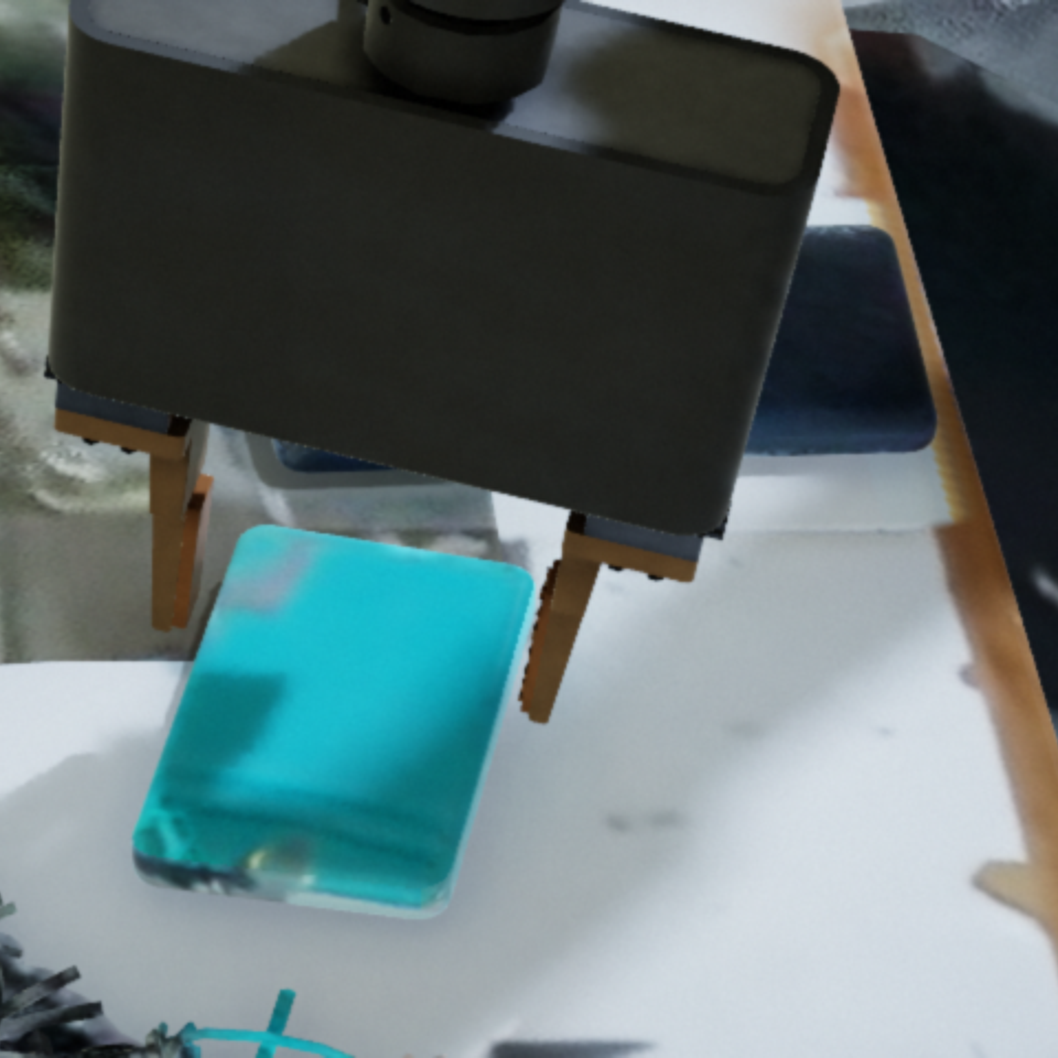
The width of the teal card holder near <314, 805> is 7.0 cm.
